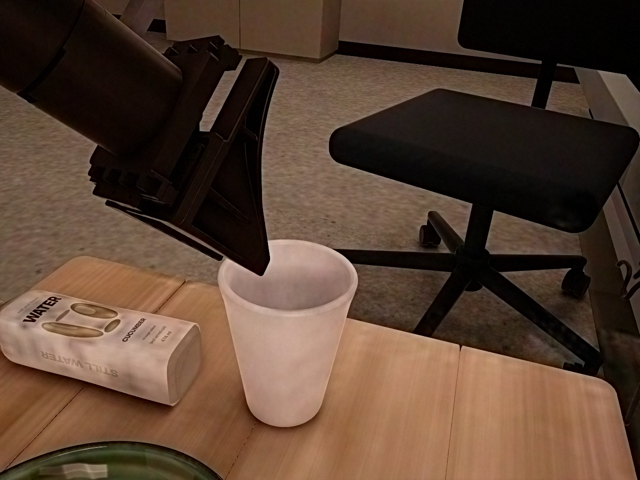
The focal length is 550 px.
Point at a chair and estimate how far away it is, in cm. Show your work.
Location: (566, 154)
Edges: (329, 141), (613, 188)
Span in the image = √((613 - 329)² + (188 - 141)²) = 288 px
Physical span ≈ 50.1 cm
Depth = focal length · physical span / span in the image = 550 · 50.1 / 288 = 95.7 cm
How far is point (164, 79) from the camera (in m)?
0.269
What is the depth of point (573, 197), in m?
0.851
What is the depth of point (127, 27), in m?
0.266
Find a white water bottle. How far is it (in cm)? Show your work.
Location: (174, 354)
Edges: (90, 382), (107, 305)
Span in the image = √((107 - 90)² + (382 - 305)²) = 79 px
Physical span ≈ 6.6 cm
Depth = focal length · physical span / span in the image = 550 · 6.6 / 79 = 45.9 cm
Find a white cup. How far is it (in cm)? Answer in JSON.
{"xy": [282, 317], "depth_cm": 36.9}
